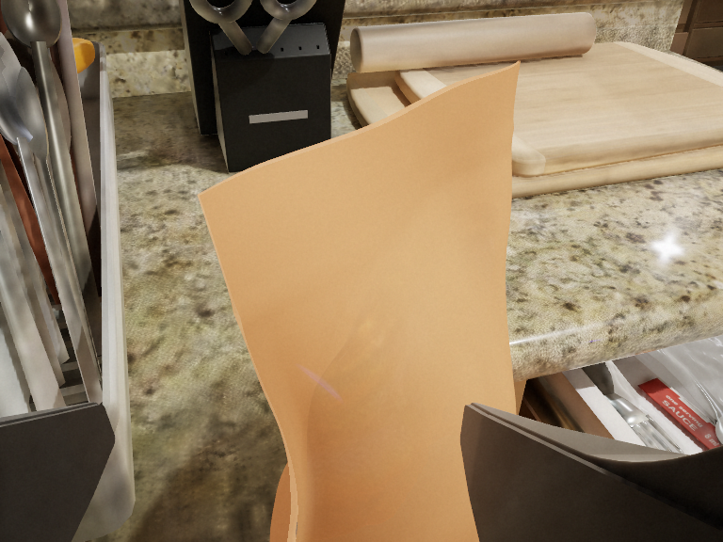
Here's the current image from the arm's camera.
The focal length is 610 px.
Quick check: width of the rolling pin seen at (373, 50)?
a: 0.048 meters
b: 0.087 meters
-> a
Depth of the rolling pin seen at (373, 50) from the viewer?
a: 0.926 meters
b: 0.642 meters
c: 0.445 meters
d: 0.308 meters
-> b
